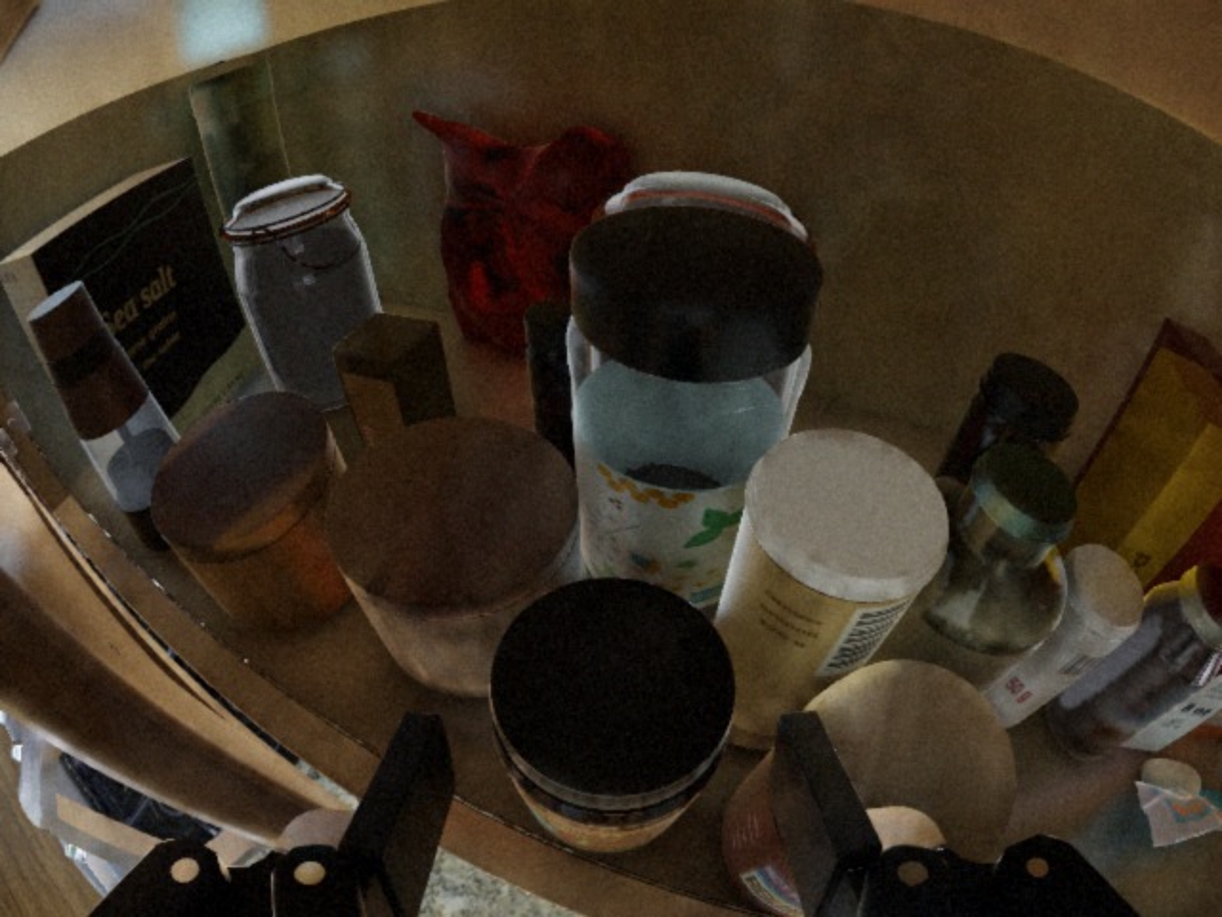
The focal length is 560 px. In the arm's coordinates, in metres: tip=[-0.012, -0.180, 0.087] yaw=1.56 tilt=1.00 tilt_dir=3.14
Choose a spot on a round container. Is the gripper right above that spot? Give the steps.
Round container: pixel (438, 537)
Going straight down, the gripper lands at: (611, 750)
Gap right in the image ≈ -0.054 m
Gap up in the image ≈ 0.068 m
Image right, in the arm's axes = (cos(yaw), sin(yaw)) = (cos(1.56), sin(1.56)) = (0.011, 1.000)
Image up, in the arm's axes = (-sin(yaw), cos(yaw)) = (-1.000, 0.011)
Move = gap right * image right + gap up * image up = -0.054 * (0.011, 1.000) + 0.068 * (-1.000, 0.011) = (-0.069, -0.053) m
Goal = tip + move = (-0.012, -0.180) + (-0.069, -0.053) = (-0.081, -0.233) m
Distance to move = sqrt((-0.069)^2 + (-0.053)^2) = 0.087 m
Lined up (within 0.02 m)? 0.087 >= 0.02, so no
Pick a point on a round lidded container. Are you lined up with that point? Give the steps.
Round lidded container: pixel (268, 459)
Going straight down, the gripper lands at: (611, 750)
Gap right in the image ≈ -0.138 m
Gap up in the image ≈ 0.107 m
Image right, in the arm's axes = (cos(yaw), sin(yaw)) = (cos(1.56), sin(1.56)) = (0.011, 1.000)
Image up, in the arm's axes = (-sin(yaw), cos(yaw)) = (-1.000, 0.011)
Move = gap right * image right + gap up * image up = -0.138 * (0.011, 1.000) + 0.107 * (-1.000, 0.011) = (-0.109, -0.137) m
Goal = tip + move = (-0.012, -0.180) + (-0.109, -0.137) = (-0.121, -0.317) m
Distance to move = sqrt((-0.109)^2 + (-0.137)^2) = 0.175 m
Lined up (within 0.02 m)? 0.175 >= 0.02, so no
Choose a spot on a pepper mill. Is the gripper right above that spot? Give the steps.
Pepper mill: pixel (88, 358)
Going straight down, the gripper lands at: (611, 750)
Gap right in the image ≈ -0.234 m
Gap up in the image ≈ 0.119 m
Image right, in the arm's axes = (cos(yaw), sin(yaw)) = (cos(1.56), sin(1.56)) = (0.011, 1.000)
Image up, in the arm's axes = (-sin(yaw), cos(yaw)) = (-1.000, 0.011)
Move = gap right * image right + gap up * image up = -0.234 * (0.011, 1.000) + 0.119 * (-1.000, 0.011) = (-0.122, -0.233) m
Goal = tip + move = (-0.012, -0.180) + (-0.122, -0.233) = (-0.134, -0.413) m
Distance to move = sqrt((-0.122)^2 + (-0.233)^2) = 0.263 m
Lined up (within 0.02 m)? 0.263 >= 0.02, so no
